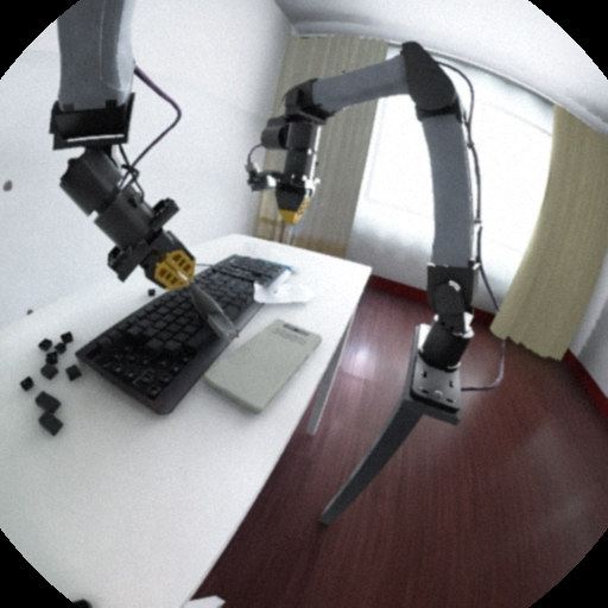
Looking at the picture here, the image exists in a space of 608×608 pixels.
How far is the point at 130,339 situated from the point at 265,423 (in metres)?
0.194

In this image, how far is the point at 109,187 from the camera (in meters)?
0.181

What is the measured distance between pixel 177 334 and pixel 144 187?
1.284 metres

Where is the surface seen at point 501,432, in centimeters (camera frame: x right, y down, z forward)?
(115.1, 75.0, 107.7)

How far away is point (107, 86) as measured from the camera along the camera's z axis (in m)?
0.104

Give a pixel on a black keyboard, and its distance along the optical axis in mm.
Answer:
(131,353), 253 mm

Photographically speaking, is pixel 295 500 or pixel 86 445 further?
pixel 295 500

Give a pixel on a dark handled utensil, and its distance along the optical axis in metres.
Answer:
(207, 303), 0.327 metres

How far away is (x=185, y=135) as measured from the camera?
1.239 m

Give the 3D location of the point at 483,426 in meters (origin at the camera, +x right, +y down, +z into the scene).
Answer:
(1.028, 0.703, 1.124)

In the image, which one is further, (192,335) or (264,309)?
(264,309)

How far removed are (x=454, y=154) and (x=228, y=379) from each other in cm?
36.8

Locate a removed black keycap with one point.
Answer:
(48,424)

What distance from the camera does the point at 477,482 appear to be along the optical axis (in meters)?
0.805

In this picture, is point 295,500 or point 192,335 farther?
point 295,500

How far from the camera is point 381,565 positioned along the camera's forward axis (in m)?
0.517

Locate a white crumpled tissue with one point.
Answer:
(287, 295)

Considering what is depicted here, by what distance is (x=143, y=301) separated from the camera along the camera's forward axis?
372 mm

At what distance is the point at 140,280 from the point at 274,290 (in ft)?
0.869

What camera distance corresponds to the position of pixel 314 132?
402 mm

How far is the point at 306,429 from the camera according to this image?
1.015m

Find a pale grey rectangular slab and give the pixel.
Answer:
[255, 366]
